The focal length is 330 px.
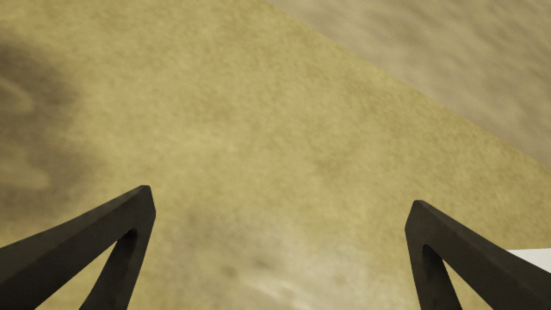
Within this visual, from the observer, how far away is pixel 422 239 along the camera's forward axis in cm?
10.2

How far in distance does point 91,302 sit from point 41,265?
3.5 cm

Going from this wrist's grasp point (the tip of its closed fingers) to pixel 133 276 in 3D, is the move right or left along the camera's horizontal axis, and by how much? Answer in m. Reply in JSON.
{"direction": "left", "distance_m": 0.046}

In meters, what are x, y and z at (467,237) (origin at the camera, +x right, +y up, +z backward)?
(0.048, -0.021, -0.082)

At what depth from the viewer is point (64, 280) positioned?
0.071 metres

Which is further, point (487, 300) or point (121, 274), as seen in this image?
point (121, 274)

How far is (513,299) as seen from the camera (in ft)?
0.211

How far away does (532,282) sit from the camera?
0.064m

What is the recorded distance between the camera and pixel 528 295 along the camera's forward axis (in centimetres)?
6.1

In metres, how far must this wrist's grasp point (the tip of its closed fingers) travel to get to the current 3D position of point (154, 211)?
0.045

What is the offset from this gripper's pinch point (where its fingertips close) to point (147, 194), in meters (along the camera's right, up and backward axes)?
(-0.045, 0.005, 0.005)

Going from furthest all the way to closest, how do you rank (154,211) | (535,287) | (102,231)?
1. (154,211)
2. (102,231)
3. (535,287)

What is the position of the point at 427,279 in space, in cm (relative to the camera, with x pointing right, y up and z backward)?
(4.6, -3.7, -9.8)

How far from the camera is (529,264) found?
70mm

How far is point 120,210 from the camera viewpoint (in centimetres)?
9.2

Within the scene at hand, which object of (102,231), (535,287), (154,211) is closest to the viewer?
(535,287)

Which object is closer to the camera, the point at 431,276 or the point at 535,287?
the point at 535,287

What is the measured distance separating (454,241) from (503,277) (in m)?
0.018

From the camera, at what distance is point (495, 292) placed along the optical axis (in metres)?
0.069

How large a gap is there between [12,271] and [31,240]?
12mm

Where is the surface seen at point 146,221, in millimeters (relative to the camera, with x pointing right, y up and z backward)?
(-43, -22, -110)

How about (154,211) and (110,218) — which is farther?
(154,211)

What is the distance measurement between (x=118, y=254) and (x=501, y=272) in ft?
0.331

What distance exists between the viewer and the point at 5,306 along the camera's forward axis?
5.7 cm
